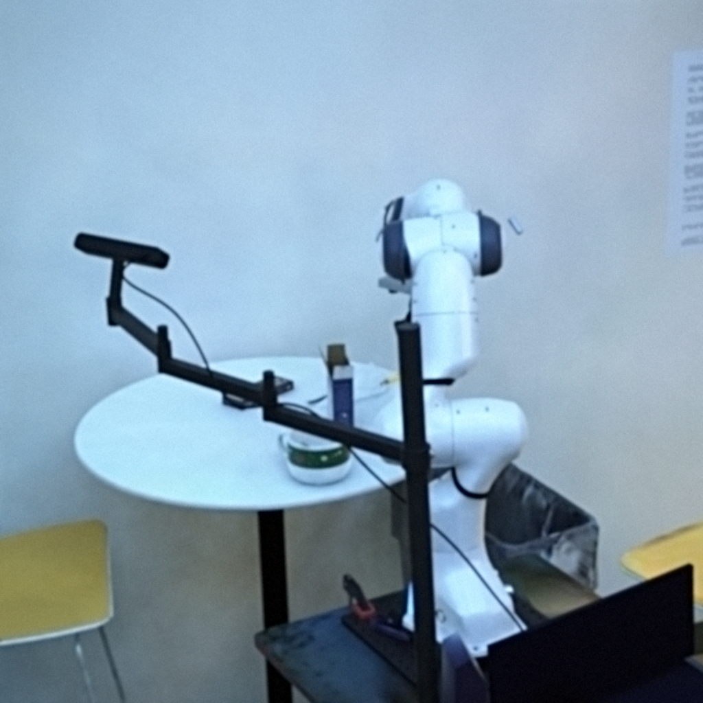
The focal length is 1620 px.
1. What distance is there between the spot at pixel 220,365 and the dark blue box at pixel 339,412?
About 0.51 metres
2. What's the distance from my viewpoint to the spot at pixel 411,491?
About 2.22 metres
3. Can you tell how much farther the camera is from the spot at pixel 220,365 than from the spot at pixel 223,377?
About 1.18 metres
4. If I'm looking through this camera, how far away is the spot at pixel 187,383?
About 3.51 metres
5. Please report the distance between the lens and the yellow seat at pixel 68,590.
About 3.24 metres
